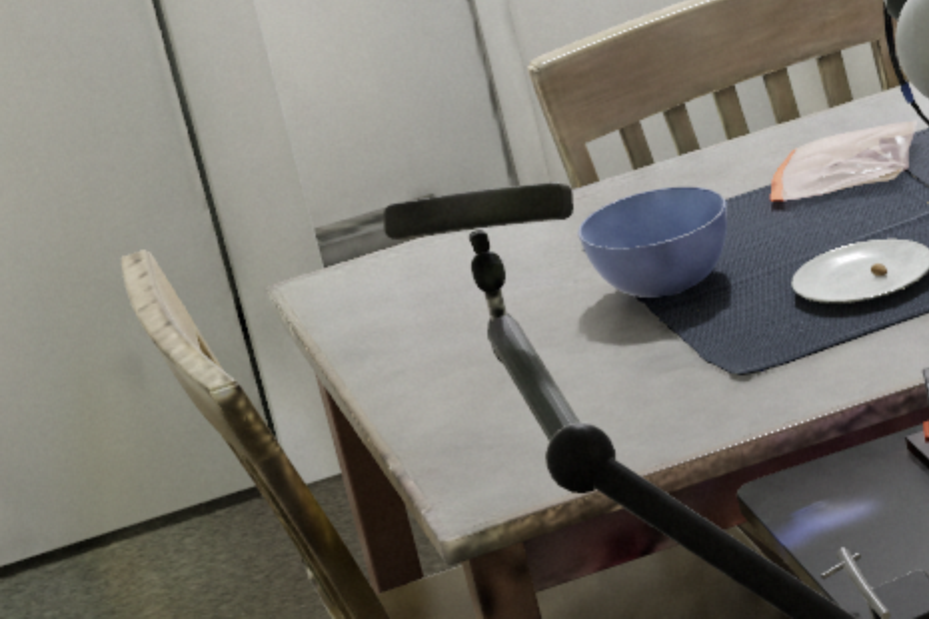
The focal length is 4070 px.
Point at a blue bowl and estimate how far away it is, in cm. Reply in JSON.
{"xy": [652, 242], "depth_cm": 410.8}
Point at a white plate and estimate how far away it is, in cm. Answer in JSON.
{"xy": [850, 272], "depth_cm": 397.2}
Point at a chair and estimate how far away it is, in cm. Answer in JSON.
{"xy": [330, 562], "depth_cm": 381.0}
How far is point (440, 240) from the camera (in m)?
4.327
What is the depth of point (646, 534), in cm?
372.0
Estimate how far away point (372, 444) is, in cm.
387.2
